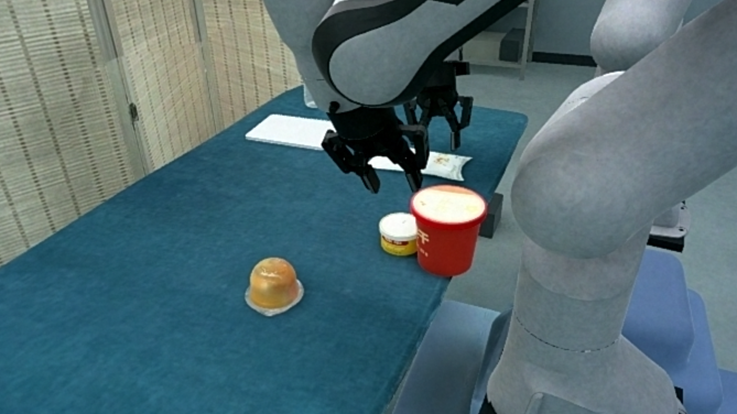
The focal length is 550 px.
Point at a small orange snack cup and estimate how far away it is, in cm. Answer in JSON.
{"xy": [271, 283], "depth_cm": 81.9}
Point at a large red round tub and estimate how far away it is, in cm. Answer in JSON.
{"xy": [436, 253], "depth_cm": 86.5}
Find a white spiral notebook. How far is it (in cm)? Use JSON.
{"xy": [295, 133], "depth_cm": 138.2}
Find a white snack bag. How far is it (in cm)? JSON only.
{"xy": [436, 164], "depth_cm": 118.9}
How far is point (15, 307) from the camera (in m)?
0.855
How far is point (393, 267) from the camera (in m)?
0.914
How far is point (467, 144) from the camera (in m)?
1.313
